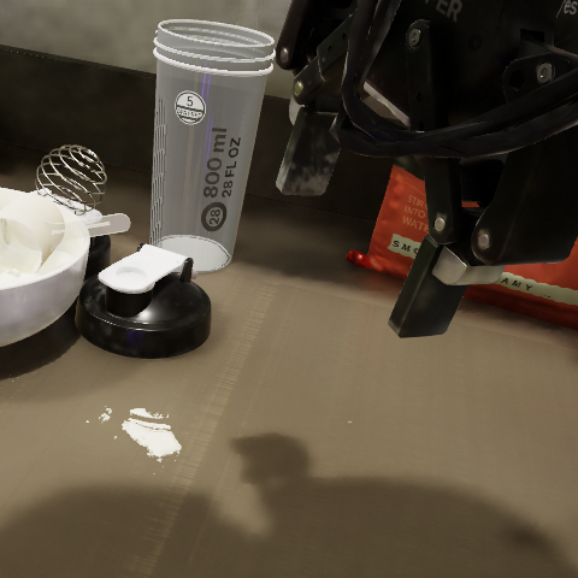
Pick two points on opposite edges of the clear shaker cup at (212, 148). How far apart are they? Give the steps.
Real size: about 8.0 cm
Endpoints: (153, 138), (252, 155)
Apparent size = sqrt((252 - 153)^2 + (155 - 138)^2) = 100 px
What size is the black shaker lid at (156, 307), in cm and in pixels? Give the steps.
Real size: about 9.4 cm
Endpoints: (84, 284), (210, 324)
Apparent size = sqrt((210 - 84)^2 + (324 - 284)^2) = 132 px
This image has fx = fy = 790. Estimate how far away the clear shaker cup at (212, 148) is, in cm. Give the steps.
Depth = focal length * real size / apparent size = 790 * 8.0 / 100 = 63.2 cm
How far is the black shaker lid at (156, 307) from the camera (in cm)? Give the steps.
Depth = focal length * real size / apparent size = 790 * 9.4 / 132 = 56.3 cm
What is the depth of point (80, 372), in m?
0.502
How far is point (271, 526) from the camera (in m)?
0.404
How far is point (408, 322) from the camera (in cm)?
26.1
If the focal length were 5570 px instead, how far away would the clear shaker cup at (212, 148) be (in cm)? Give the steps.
Depth = focal length * real size / apparent size = 5570 * 8.0 / 100 = 445.6 cm
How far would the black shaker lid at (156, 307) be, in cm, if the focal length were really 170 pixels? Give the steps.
Depth = focal length * real size / apparent size = 170 * 9.4 / 132 = 12.1 cm
